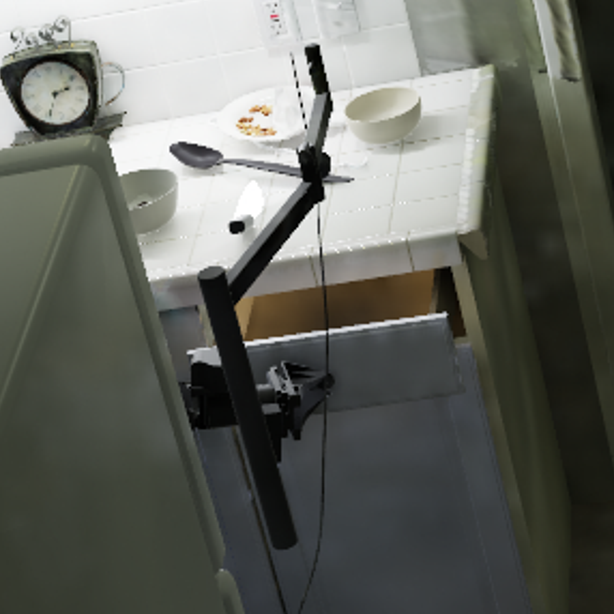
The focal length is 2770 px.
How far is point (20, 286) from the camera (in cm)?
257.9
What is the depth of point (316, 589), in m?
4.689
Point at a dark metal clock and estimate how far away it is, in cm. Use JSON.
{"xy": [74, 91], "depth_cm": 493.1}
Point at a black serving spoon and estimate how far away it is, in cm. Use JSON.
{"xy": [209, 155], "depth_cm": 478.1}
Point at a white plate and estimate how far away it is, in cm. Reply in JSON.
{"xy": [247, 112], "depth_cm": 488.6}
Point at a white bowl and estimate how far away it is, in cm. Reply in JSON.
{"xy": [398, 108], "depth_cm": 474.7}
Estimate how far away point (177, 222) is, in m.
4.604
